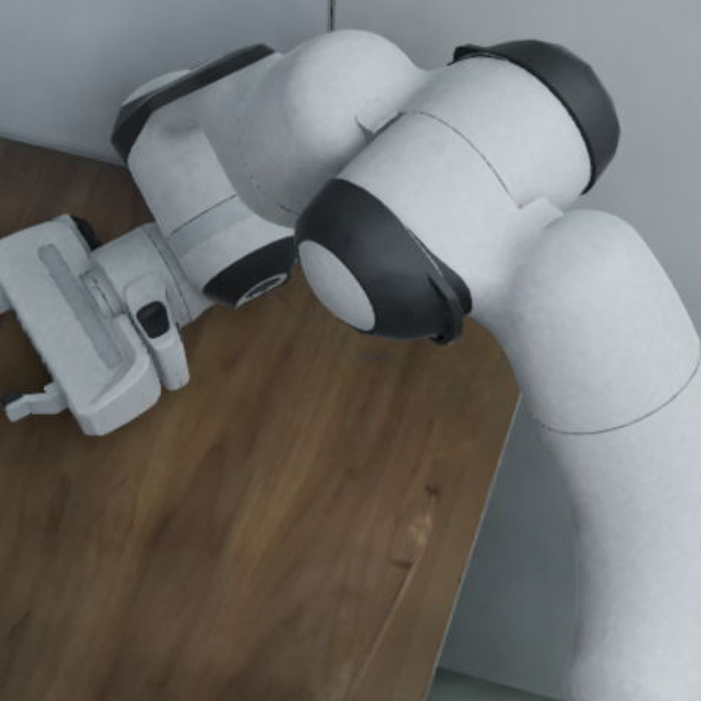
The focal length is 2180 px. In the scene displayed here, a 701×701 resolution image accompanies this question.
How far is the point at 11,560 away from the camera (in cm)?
171.3

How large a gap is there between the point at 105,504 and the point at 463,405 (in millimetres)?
309

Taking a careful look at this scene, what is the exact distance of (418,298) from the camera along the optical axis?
1278 millimetres

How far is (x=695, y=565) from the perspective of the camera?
4.408ft

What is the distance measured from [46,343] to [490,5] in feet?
1.433

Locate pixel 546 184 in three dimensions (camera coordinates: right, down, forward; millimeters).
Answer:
(116, -98, 1311)

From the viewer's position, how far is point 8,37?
1897 millimetres

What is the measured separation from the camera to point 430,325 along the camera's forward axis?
4.255ft

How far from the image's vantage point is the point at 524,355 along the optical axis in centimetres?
129.4

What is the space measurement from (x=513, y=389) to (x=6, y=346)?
429mm

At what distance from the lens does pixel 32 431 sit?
1.790 metres

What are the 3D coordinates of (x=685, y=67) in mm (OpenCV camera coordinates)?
(255, -216, 1703)

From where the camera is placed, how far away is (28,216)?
1.932 meters

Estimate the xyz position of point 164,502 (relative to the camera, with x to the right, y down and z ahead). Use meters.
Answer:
(-0.150, 0.123, 1.751)

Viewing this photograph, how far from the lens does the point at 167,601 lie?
5.560ft
